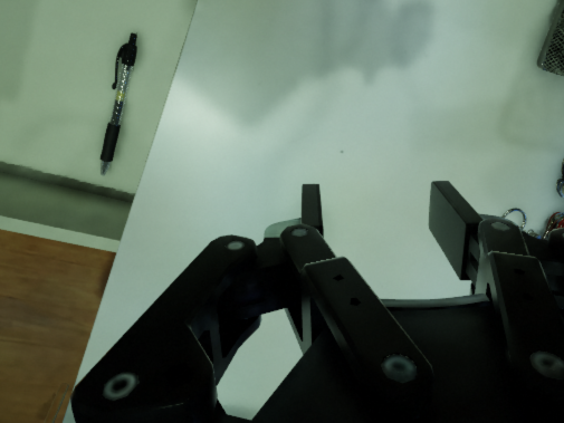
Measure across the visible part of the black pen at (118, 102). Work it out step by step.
Real span ≈ 13.9 cm
Edges: (105, 173), (131, 33)
Span in the image = √((131 − 105)² + (173 − 33)²) = 142 px
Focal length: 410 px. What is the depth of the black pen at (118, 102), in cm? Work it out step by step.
Depth = focal length × real span ÷ span in the image = 410 × 13.9 ÷ 142 = 40.1 cm
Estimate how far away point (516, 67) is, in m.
0.32
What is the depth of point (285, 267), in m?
0.12
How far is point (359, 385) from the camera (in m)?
0.07
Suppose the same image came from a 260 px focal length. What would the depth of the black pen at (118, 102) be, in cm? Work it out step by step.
Depth = focal length × real span ÷ span in the image = 260 × 13.9 ÷ 142 = 25.5 cm
